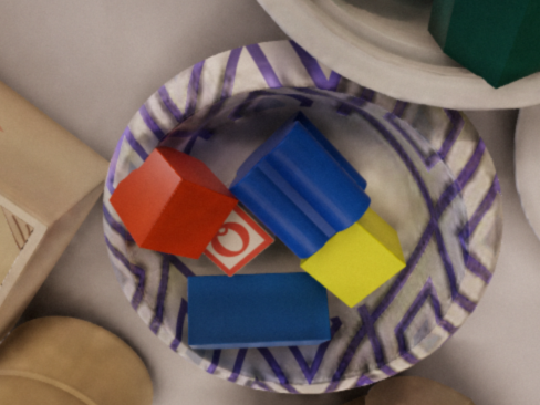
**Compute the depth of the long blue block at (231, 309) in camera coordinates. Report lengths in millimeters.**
Close to 190 mm.

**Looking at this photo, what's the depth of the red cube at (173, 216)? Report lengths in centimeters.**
15.6 cm from the camera.

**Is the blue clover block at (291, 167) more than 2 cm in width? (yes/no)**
yes

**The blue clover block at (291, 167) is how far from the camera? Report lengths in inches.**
Close to 6.2 in.

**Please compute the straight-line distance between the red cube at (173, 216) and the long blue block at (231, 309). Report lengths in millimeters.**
I'd say 53 mm.

